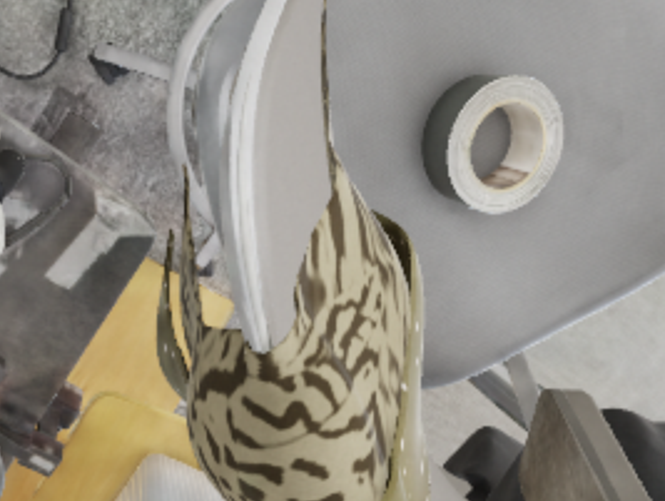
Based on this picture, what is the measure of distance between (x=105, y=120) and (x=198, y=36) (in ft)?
1.10

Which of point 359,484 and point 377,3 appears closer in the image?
point 359,484

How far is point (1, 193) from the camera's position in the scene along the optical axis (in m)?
0.40

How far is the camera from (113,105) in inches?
48.90

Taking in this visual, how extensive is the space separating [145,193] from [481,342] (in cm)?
82.8

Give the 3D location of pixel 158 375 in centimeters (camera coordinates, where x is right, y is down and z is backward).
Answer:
(-38.7, 27.7, -137.8)

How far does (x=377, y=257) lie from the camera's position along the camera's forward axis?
0.24 meters

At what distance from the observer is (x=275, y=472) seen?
0.18m

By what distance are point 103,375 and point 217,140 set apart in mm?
1058

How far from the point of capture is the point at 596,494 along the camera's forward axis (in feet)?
0.26

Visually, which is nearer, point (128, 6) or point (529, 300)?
point (529, 300)

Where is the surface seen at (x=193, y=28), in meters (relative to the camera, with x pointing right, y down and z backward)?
(-0.215, -0.333, -1.007)

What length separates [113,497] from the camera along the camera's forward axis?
0.71m

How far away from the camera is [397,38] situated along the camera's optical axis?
59.2cm

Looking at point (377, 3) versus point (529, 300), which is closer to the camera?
point (377, 3)

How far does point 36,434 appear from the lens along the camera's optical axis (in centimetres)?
47.6
